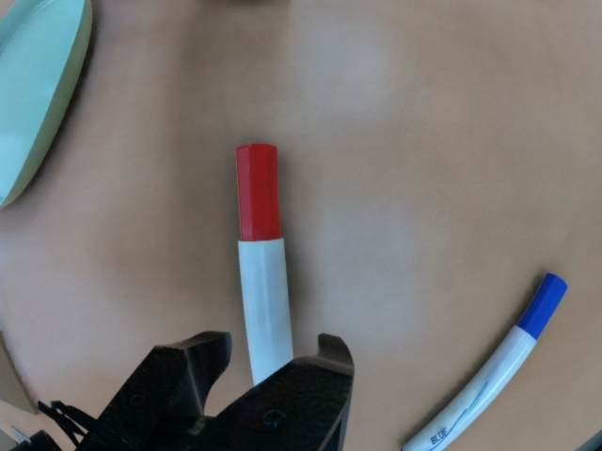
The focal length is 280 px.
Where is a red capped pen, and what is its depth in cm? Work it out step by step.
Position in the image: (262, 257)
Opposite edges: (244, 313), (288, 309)
Size in the image = √((288 − 244)² + (313 − 309)²) = 44 px
Physical size ≈ 1.6 cm
Depth = focal length × physical size / size in the image = 280 × 1.6 / 44 = 10.2 cm
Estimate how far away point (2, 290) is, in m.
0.12
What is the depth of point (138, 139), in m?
0.11
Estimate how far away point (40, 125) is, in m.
0.09
